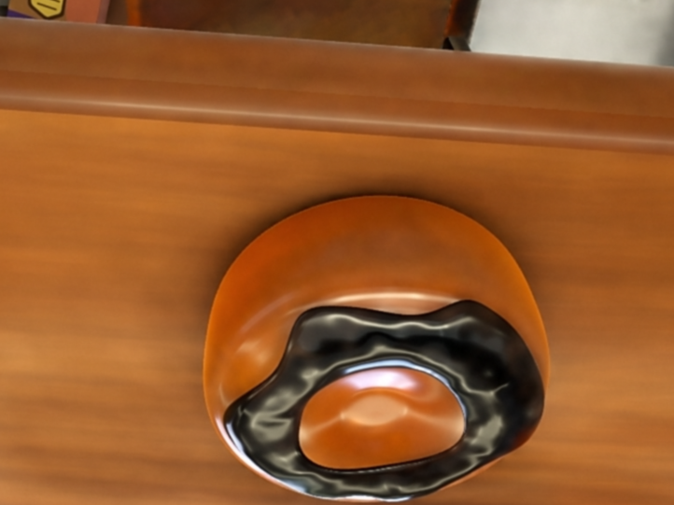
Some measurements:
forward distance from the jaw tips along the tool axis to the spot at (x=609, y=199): 3 centimeters
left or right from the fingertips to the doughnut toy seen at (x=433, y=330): right
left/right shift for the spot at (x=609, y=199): right by 5 centimeters
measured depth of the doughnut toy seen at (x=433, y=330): 10 centimeters
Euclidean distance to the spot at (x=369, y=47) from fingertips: 7 centimeters
